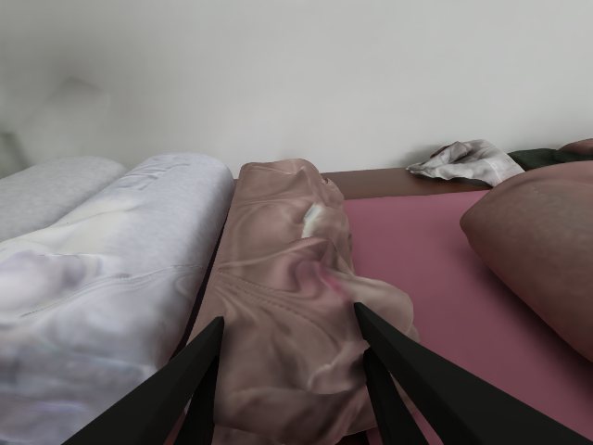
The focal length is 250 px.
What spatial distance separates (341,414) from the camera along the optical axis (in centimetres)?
10.0

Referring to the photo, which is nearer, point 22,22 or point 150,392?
point 150,392

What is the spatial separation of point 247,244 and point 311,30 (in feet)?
1.320

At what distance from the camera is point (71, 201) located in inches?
9.35

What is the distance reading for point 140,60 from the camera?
377 millimetres

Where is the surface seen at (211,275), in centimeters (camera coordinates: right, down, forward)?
(-5.0, 3.1, 14.5)

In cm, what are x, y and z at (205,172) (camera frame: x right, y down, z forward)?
(-10.4, -5.6, 27.9)

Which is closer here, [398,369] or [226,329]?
[398,369]

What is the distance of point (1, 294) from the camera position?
103 millimetres

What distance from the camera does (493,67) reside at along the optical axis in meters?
0.460

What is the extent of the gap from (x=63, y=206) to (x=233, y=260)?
0.204 m

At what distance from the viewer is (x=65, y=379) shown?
0.096 m

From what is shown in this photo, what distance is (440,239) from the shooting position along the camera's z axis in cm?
28.1

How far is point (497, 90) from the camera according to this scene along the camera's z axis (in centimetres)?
48.4

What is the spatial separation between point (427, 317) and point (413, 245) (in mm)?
98

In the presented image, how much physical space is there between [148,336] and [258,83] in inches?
16.39

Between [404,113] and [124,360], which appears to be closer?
[124,360]
